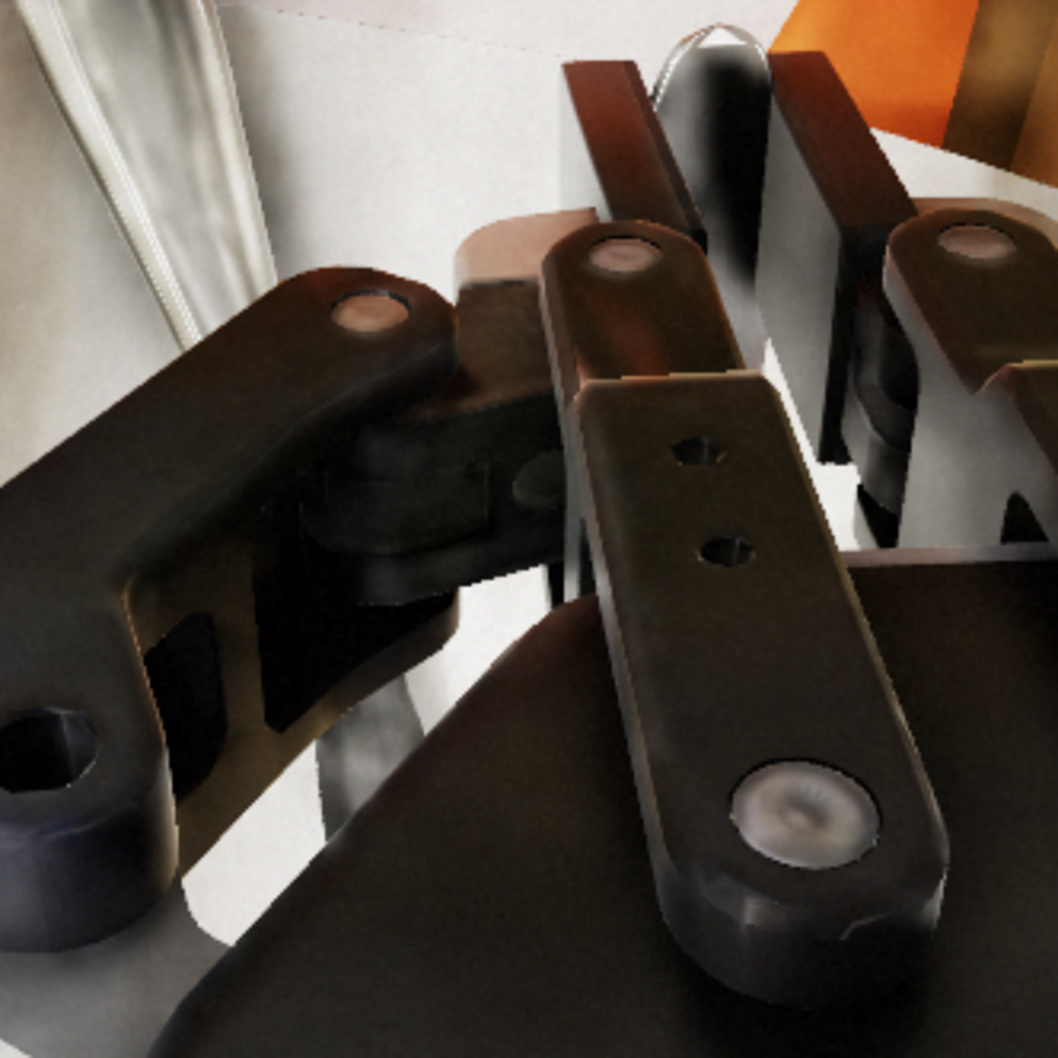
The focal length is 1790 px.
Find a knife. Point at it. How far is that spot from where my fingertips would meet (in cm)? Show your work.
Where the fingertips would meet: at (687, 154), depth ~ 17.1 cm
Knife: at (167, 74), depth ~ 18.9 cm
Ahead = object depth - fingertip depth = 18.9 - 17.1 = 1.8 cm
Right of the fingertips ~ -5.2 cm
Down from the fingertips ~ -1.0 cm
Total distance = sqrt(ahead**2 + right**2 + down**2) = sqrt(1.8**2 + (-5.2)**2 + (-1.0)**2) = 5.6 cm
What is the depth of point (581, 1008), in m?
0.075
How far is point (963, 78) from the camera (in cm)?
20.9
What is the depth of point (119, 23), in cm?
18.6
